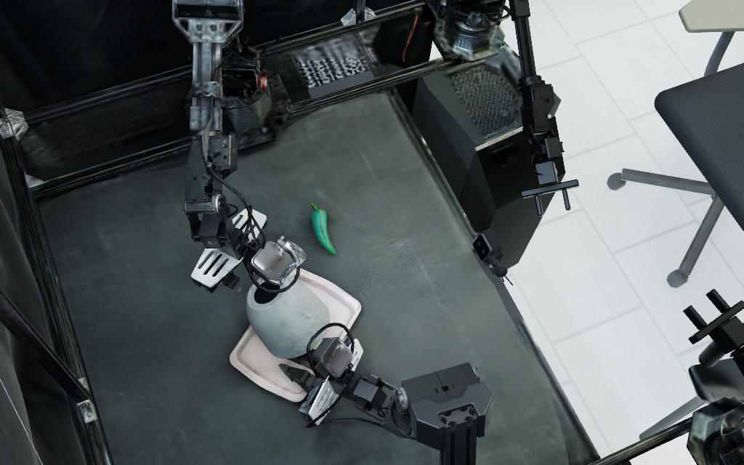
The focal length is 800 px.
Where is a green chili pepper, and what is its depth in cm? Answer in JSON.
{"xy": [321, 224], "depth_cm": 149.5}
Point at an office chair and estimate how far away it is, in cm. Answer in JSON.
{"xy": [704, 126], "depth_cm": 209.8}
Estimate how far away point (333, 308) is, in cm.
144.4
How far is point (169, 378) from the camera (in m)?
1.366
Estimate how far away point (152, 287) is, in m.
1.442
